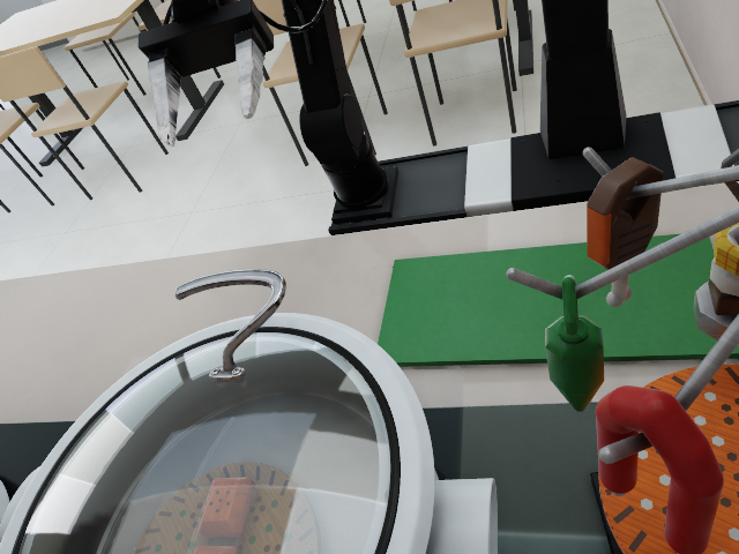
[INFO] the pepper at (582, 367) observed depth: 25cm
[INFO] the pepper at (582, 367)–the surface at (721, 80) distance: 217cm
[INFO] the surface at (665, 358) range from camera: 49cm
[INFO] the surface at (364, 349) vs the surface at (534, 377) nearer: the surface at (364, 349)
